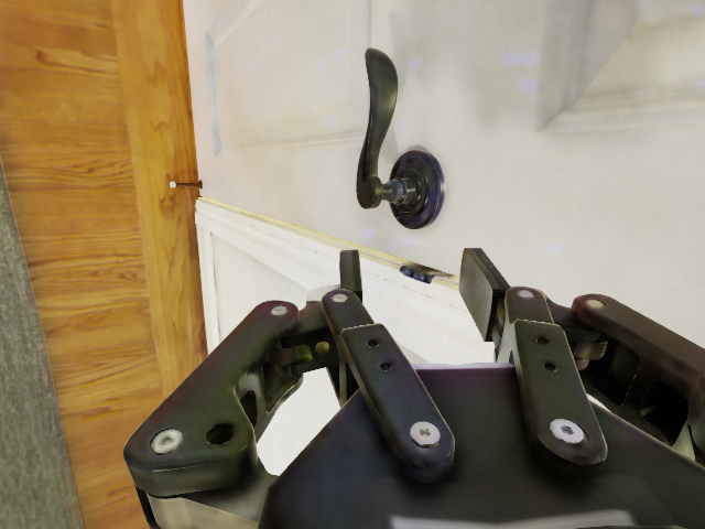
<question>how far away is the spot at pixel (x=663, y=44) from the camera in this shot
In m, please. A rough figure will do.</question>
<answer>Roughly 0.18 meters.</answer>
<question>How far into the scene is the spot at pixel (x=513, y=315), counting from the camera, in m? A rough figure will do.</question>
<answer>Roughly 0.11 meters.</answer>
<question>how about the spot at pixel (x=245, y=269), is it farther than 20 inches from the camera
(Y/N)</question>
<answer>Y.</answer>
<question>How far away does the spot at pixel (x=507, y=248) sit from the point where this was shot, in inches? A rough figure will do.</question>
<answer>Roughly 10 inches.</answer>
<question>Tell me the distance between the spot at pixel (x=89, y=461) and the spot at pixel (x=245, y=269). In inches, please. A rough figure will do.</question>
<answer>Roughly 32 inches.</answer>
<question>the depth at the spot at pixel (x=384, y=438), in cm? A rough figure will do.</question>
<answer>Roughly 7 centimeters.</answer>
